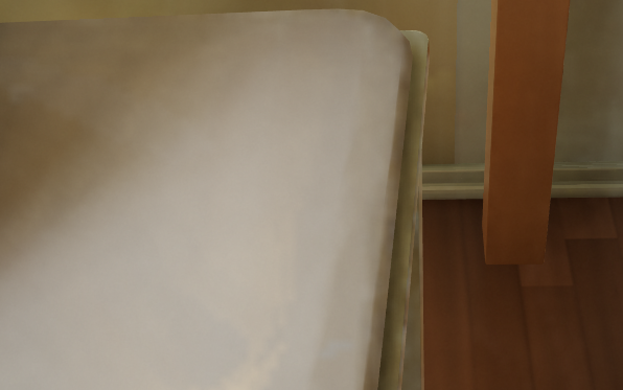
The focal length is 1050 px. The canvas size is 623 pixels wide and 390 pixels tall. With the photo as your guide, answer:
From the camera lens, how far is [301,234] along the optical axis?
49.8 cm

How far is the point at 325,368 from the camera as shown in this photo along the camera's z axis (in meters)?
0.442

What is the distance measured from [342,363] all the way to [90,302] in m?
0.116

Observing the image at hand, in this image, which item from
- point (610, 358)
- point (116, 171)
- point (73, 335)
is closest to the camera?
point (73, 335)

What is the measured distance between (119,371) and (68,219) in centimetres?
10.3

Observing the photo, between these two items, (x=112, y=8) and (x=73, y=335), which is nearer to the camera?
(x=73, y=335)

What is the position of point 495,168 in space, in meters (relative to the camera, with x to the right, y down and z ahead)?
(0.185, -0.026, 1.051)

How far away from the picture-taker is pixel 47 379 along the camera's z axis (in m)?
0.437

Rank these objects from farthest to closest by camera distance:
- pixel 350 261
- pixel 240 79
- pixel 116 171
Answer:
1. pixel 240 79
2. pixel 116 171
3. pixel 350 261

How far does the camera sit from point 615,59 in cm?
110.7

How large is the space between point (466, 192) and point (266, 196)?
2.374ft

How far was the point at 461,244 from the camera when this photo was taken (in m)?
1.170

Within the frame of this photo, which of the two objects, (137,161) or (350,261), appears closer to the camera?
(350,261)

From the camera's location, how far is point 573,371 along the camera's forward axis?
3.372 ft

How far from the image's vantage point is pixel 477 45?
1107mm

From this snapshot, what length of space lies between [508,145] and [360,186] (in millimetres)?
531

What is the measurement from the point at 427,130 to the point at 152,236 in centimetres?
72.5

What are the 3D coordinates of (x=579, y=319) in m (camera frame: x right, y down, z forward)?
(0.275, 0.128, 1.076)

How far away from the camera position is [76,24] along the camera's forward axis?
65.5 cm

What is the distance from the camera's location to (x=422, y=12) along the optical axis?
42.61 inches

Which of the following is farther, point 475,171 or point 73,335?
point 475,171

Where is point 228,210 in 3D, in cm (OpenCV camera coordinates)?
(-4.0, 0.8, 51.0)

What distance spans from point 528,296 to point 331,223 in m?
0.647
